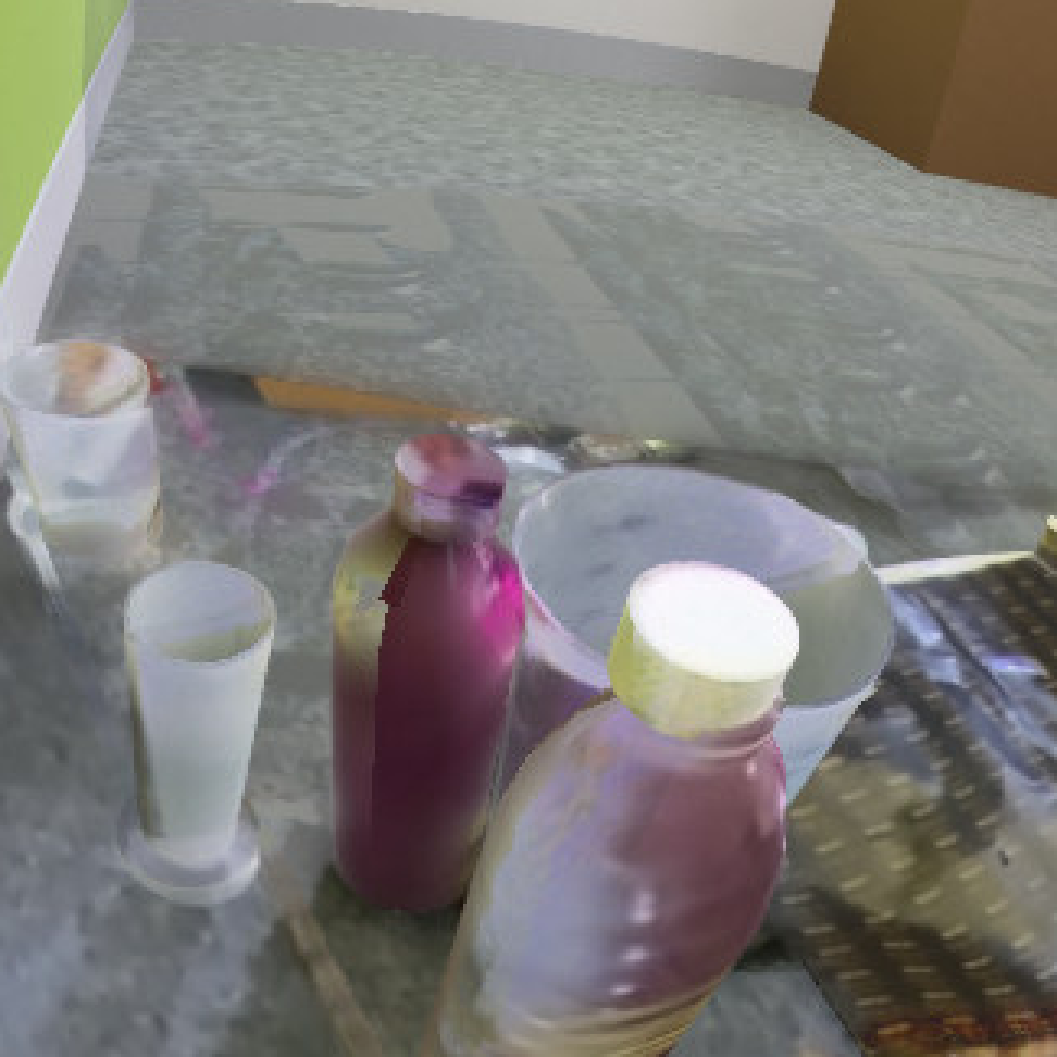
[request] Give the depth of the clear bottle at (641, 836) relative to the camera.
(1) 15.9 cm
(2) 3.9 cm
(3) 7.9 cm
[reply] 1
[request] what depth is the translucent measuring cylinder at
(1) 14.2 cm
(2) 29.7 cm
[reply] 2
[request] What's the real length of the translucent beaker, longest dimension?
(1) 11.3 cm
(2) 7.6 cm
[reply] 1
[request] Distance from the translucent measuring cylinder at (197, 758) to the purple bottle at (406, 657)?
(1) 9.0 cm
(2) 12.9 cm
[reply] 1
